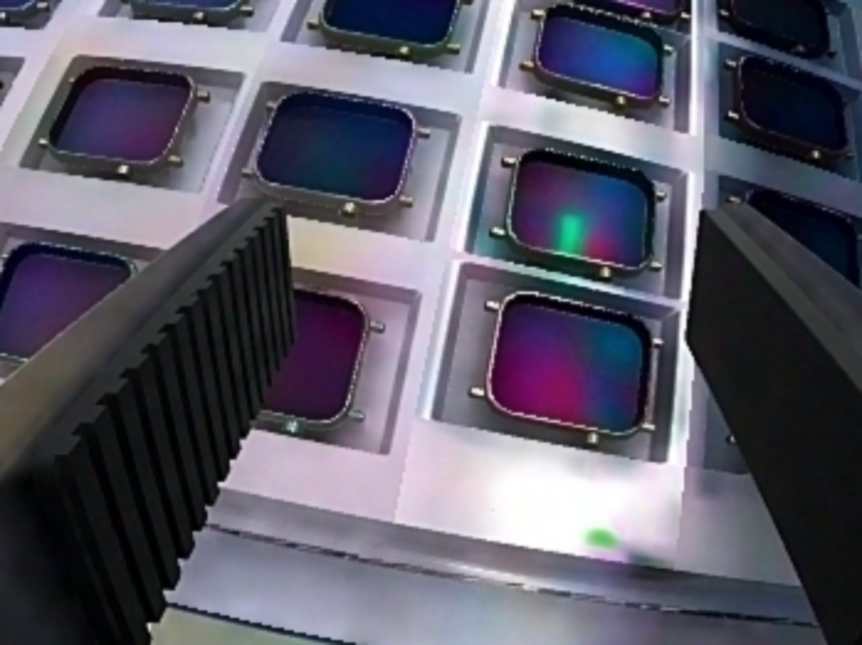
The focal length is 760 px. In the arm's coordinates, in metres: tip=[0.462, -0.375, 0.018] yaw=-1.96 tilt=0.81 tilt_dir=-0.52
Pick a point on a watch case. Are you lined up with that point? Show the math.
Watch case: pixel (584, 359)
Going straight down, the gripper lands at: (437, 425)
Offset right in the picture ≈ 0.041 m
Offset up in the picture ≈ 0.021 m
Picture right, in the arm's axes = (cos(yaw), sin(yaw)) = (cos(-1.96), sin(-1.96)) = (-0.379, -0.925)
Picture up, in the arm's axes = (-sin(yaw), cos(yaw)) = (0.925, -0.379)
Move = offset right · picture right + offset up · picture up = 0.041 · (-0.379, -0.925) + 0.021 · (0.925, -0.379) = (0.004, -0.046) m
Goal = tip + move = (0.462, -0.375) + (0.004, -0.046) = (0.466, -0.421) m
Length of the move = √(0.004² + (-0.046)²) = 0.046 m
Lined up (within 0.02 m)? 0.046 ≥ 0.02, so no
